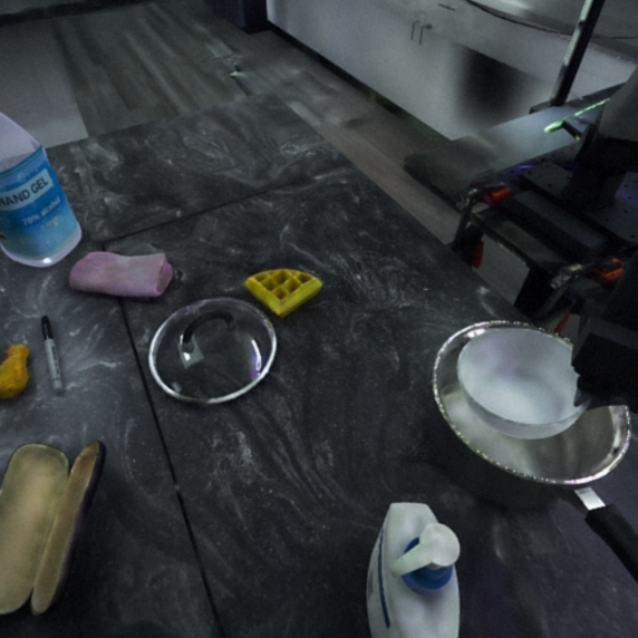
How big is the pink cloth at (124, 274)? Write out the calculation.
Actual size ≈ 15.0 cm
Edges: (70, 273), (171, 275)
Size in the image = √((171 − 70)² + (275 − 273)²) = 101 px
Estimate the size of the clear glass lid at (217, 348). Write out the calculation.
Actual size ≈ 16.9 cm
Edges: (150, 371), (274, 330)
Size in the image = √((274 − 150)² + (371 − 330)²) = 131 px
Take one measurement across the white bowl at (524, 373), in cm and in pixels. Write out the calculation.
Actual size ≈ 11.6 cm
Edges: (500, 328), (542, 438)
Size in the image = √((542 − 500)² + (438 − 328)²) = 118 px
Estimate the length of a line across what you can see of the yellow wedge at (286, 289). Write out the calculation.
Actual size ≈ 6.6 cm
Edges: (273, 270), (298, 306)
Size in the image = √((298 − 273)² + (306 − 270)²) = 44 px
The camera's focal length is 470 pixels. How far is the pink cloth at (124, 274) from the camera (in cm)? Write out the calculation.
Distance from the camera = focal length × actual size / size in the image = 470 × 15.0 / 101 = 69.8 cm
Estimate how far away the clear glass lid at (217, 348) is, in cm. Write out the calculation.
Distance from the camera = focal length × actual size / size in the image = 470 × 16.9 / 131 = 60.6 cm
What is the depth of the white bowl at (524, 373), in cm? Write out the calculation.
Distance from the camera = focal length × actual size / size in the image = 470 × 11.6 / 118 = 46.2 cm
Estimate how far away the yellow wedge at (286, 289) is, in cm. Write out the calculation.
Distance from the camera = focal length × actual size / size in the image = 470 × 6.6 / 44 = 70.5 cm
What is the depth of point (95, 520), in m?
0.489
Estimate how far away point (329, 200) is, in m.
0.855
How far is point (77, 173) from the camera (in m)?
0.959
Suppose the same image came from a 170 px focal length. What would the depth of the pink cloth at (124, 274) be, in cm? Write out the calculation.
Distance from the camera = focal length × actual size / size in the image = 170 × 15.0 / 101 = 25.2 cm
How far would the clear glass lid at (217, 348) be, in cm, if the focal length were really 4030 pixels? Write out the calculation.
Distance from the camera = focal length × actual size / size in the image = 4030 × 16.9 / 131 = 519.9 cm
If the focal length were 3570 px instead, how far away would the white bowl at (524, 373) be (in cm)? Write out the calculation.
Distance from the camera = focal length × actual size / size in the image = 3570 × 11.6 / 118 = 350.9 cm
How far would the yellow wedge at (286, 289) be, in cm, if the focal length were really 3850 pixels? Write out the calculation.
Distance from the camera = focal length × actual size / size in the image = 3850 × 6.6 / 44 = 577.5 cm
